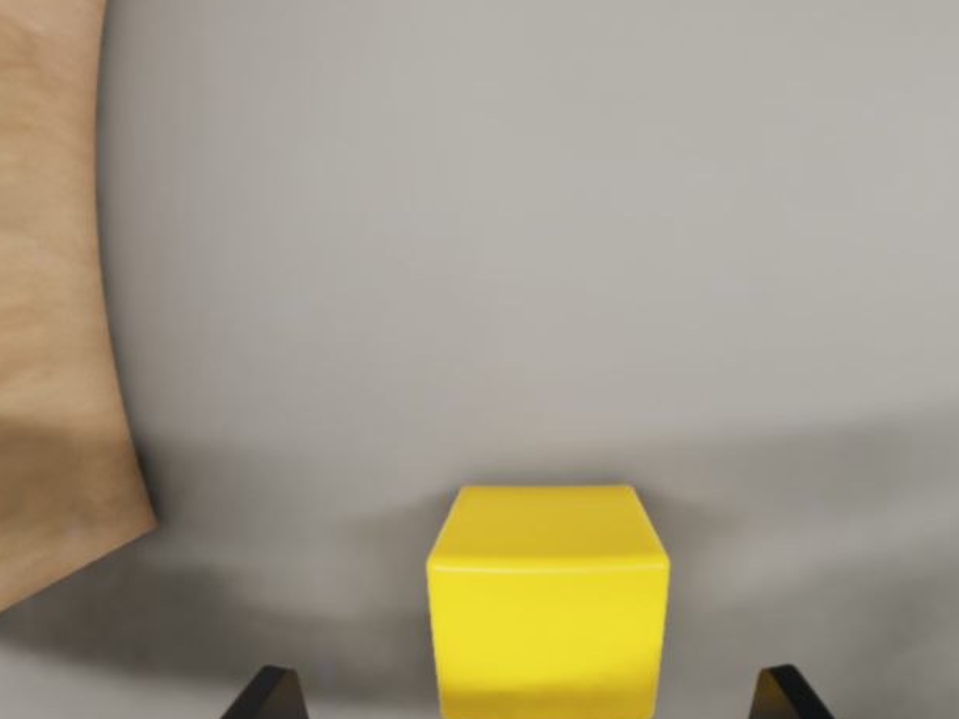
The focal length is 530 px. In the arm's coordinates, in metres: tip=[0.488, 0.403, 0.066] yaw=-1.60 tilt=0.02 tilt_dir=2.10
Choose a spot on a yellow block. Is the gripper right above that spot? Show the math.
Yellow block: pixel (552, 594)
Going straight down, the gripper lands at: (528, 665)
Error right in the picture ~ 0.005 m
Error up in the picture ~ 0.018 m
Picture right, in the arm's axes = (cos(yaw), sin(yaw)) = (cos(-1.60), sin(-1.60)) = (-0.029, -1.000)
Picture up, in the arm's axes = (-sin(yaw), cos(yaw)) = (1.000, -0.029)
Move = error right * picture right + error up * picture up = 0.005 * (-0.029, -1.000) + 0.018 * (1.000, -0.029) = (0.018, -0.006) m
New position = tip + move = (0.488, 0.403) + (0.018, -0.006) = (0.506, 0.397) m
Length of the move = sqrt(0.018**2 + (-0.006)**2) = 0.019 m
Lined up (within 0.02 m)? 0.019 < 0.02, so yes
